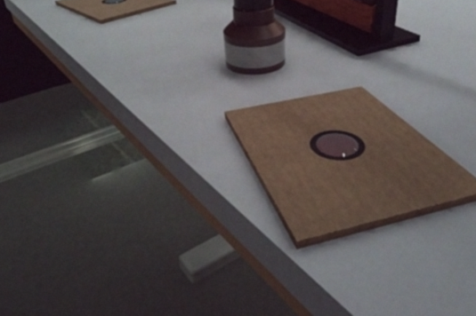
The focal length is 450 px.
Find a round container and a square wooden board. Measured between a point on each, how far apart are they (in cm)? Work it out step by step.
Round container: pixel (265, 51), depth: about 36.0 cm
Square wooden board: pixel (367, 160), depth: about 25.0 cm
Gap in the image plane: about 8.9 cm
Depth gap = 36.0 - 25.0 = 11.0 cm
Total distance = sqrt(gap in the image plane^2 + depth gap^2) = sqrt(8.9^2 + 11.0^2) = 14.1 cm
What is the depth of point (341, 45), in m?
0.409
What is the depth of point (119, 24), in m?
0.506
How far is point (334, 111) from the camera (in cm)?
30.0
